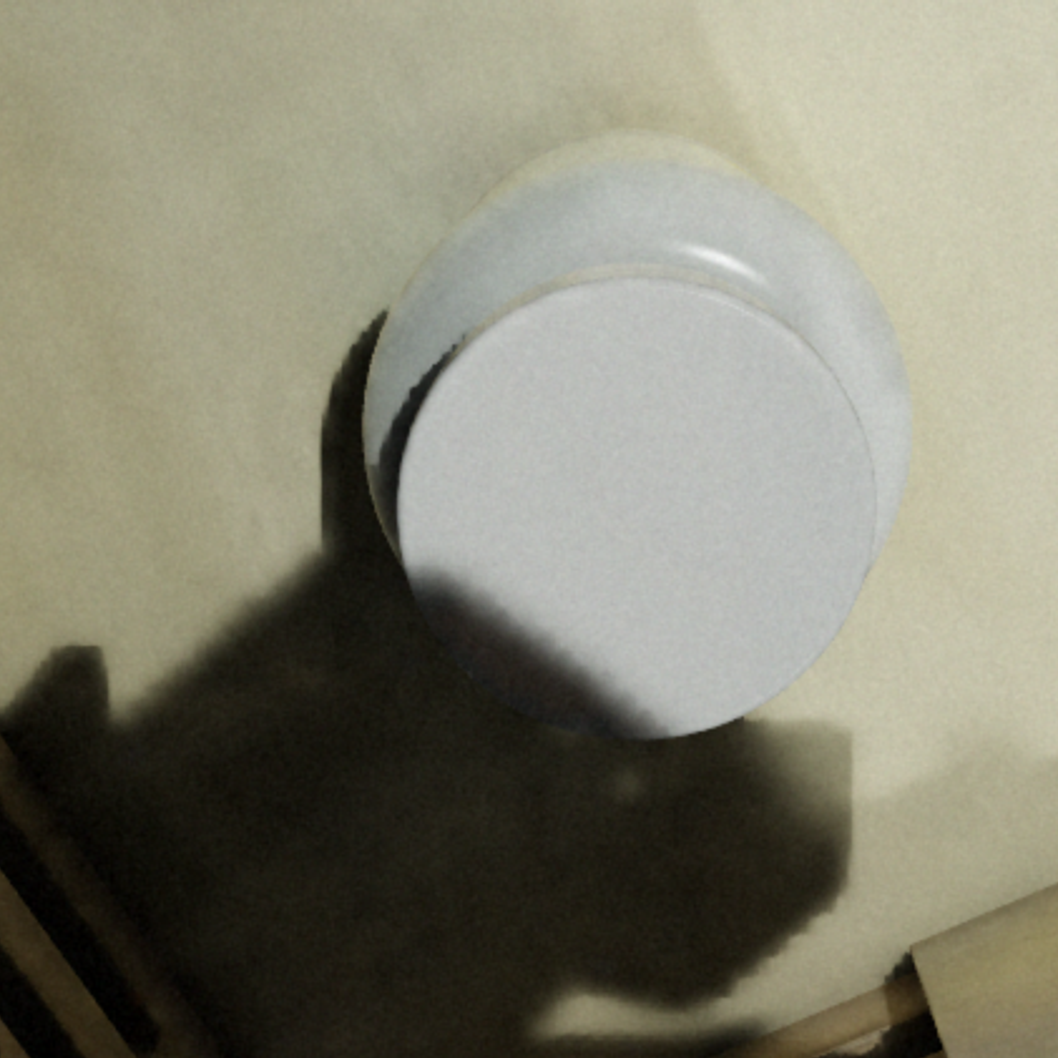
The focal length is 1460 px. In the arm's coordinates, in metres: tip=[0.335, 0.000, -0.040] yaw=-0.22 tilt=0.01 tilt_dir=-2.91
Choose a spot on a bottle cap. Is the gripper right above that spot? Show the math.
Bottle cap: at (657, 541)
Spot straight below the gripper: (634, 740)
Gap right in the picture ~ 0.002 m
Gap up in the picture ~ 0.018 m
Picture right, in the arm's axes = (cos(yaw), sin(yaw)) = (cos(-0.22), sin(-0.22)) = (0.976, -0.218)
Picture up, in the arm's axes = (-sin(yaw), cos(yaw)) = (0.218, 0.976)
Move = gap right * picture right + gap up * picture up = 0.002 * (0.976, -0.218) + 0.018 * (0.218, 0.976) = (0.006, 0.017) m
Target = tip + move = (0.335, 0.000) + (0.006, 0.017) = (0.341, 0.017) m
Distance to move = sqrt(0.006**2 + 0.017**2) = 0.018 m
Lined up (within 0.02 m)? 0.018 < 0.02, so yes
